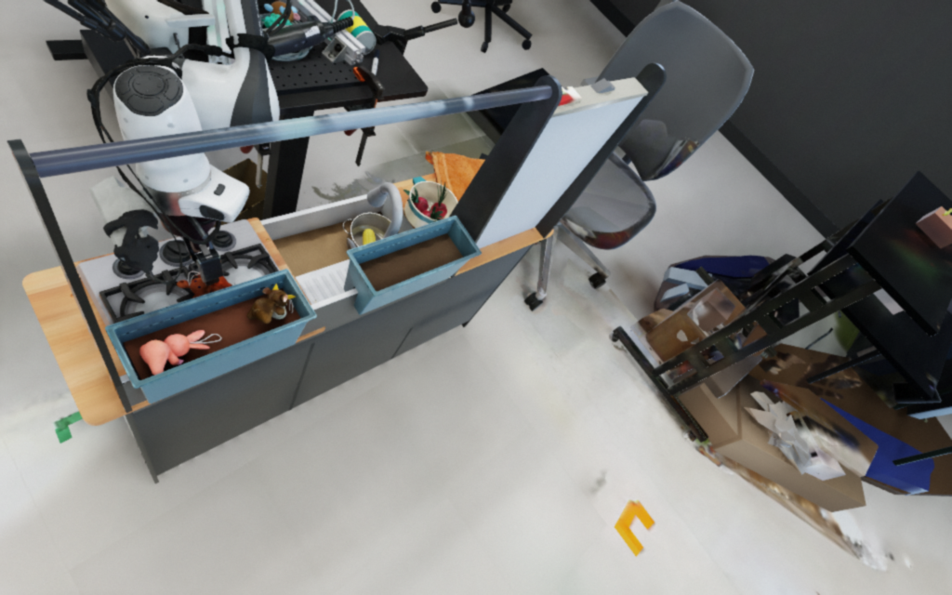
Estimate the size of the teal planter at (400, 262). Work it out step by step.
Physical span: about 27.5 cm
Edge pixels: (344, 286), (469, 234)
Span in the image = sqrt((469 - 344)^2 + (286 - 234)^2) = 135 px
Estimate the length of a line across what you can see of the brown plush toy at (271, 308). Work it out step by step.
Physical span: about 6.0 cm
Edge pixels: (262, 322), (283, 292)
Span in the image = sqrt((283 - 262)^2 + (322 - 292)^2) = 37 px
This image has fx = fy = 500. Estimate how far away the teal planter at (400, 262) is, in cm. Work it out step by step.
Depth = focal length * physical span / span in the image = 500 * 27.5 / 135 = 101.9 cm
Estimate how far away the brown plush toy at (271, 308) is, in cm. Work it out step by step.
Depth = focal length * physical span / span in the image = 500 * 6.0 / 37 = 81.1 cm
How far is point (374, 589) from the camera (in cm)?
129.2
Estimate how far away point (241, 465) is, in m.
1.32
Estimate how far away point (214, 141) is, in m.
0.49
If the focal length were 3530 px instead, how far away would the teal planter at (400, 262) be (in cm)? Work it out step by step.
Depth = focal length * physical span / span in the image = 3530 * 27.5 / 135 = 719.1 cm
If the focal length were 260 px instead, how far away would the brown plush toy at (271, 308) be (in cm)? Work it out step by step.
Depth = focal length * physical span / span in the image = 260 * 6.0 / 37 = 42.2 cm
